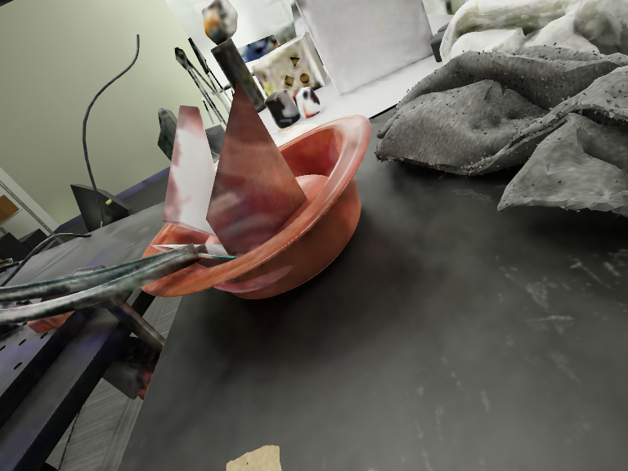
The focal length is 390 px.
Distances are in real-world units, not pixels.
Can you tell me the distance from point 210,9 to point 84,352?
112.2 centimetres

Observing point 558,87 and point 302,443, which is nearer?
point 302,443

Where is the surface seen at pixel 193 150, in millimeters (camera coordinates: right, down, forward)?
(-78, -55, 254)

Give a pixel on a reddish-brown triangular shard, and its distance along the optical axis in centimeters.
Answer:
(217, 208), 21.1 centimeters

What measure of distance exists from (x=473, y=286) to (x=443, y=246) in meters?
0.034

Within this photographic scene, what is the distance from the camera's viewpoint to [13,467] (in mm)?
201

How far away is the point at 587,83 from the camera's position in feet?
0.630

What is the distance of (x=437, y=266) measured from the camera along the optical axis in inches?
7.37

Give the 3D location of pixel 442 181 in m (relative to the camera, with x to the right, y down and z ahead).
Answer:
(0.083, -0.034, 0.244)

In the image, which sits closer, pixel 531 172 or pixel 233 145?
pixel 531 172

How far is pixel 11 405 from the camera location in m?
0.245

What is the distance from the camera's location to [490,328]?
14.7 cm

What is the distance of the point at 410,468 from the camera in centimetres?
12.2

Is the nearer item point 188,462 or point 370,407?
point 370,407

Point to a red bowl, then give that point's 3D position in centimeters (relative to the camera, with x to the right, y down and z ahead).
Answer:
(315,157), at (0.1, -6.1, 30.0)

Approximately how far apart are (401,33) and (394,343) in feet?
2.642

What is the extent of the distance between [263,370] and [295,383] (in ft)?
0.075

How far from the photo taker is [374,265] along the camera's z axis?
21.1 cm

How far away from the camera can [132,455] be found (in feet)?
0.611
